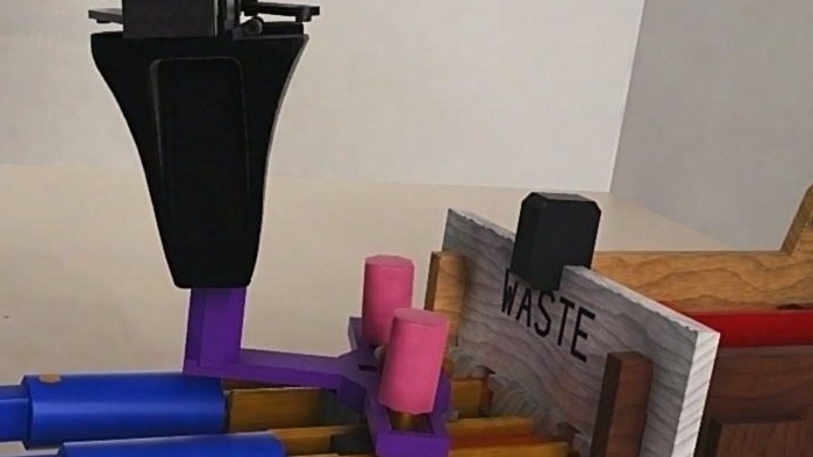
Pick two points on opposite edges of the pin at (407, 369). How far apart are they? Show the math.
Physical span ~ 1.5 cm
Edge pixels: (383, 364), (439, 376)
Span in the image = sqrt((439 - 383)**2 + (376 - 364)**2) = 57 px
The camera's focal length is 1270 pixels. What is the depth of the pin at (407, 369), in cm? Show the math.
Distance = focal length * physical span / span in the image = 1270 * 1.5 / 57 = 33.4 cm
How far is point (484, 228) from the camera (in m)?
0.42
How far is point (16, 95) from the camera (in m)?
1.06
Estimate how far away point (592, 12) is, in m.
1.16
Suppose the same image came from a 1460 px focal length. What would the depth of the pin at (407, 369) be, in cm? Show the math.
Distance = focal length * physical span / span in the image = 1460 * 1.5 / 57 = 38.4 cm
